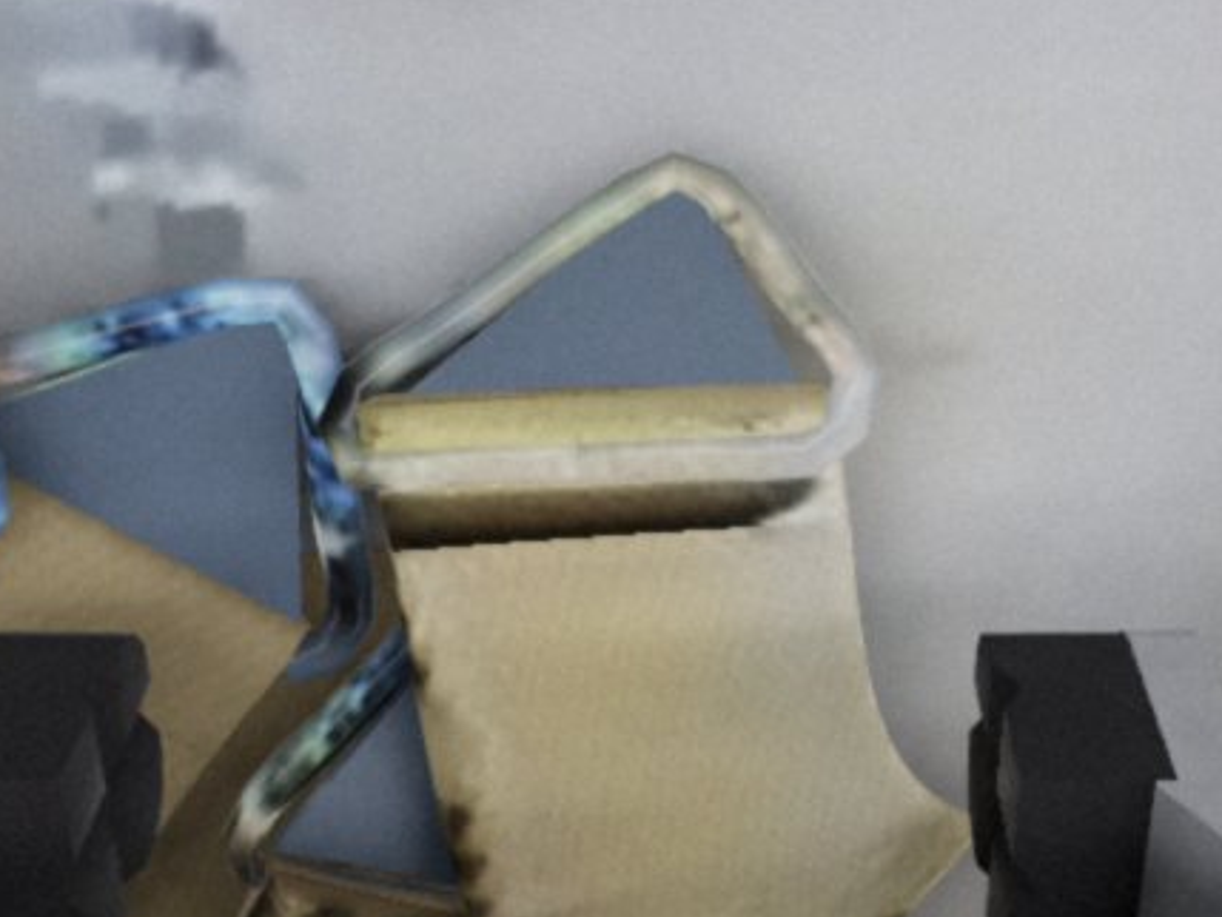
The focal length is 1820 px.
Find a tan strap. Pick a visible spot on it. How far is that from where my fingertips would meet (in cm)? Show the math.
Where the fingertips would meet: pixel (564, 694), depth ~ 13.1 cm
Tan strap: pixel (562, 519), depth ~ 15.5 cm
Ahead = object depth - fingertip depth = 15.5 - 13.1 = 2.4 cm
Right of the fingertips ~ -0.2 cm
Down from the fingertips ~ -0.9 cm
Distance = sqrt(ahead**2 + right**2 + down**2) = sqrt(2.4**2 + (-0.2)**2 + (-0.9)**2) = 2.6 cm
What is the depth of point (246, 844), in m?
0.169
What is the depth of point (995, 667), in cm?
12.1
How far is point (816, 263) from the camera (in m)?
0.164
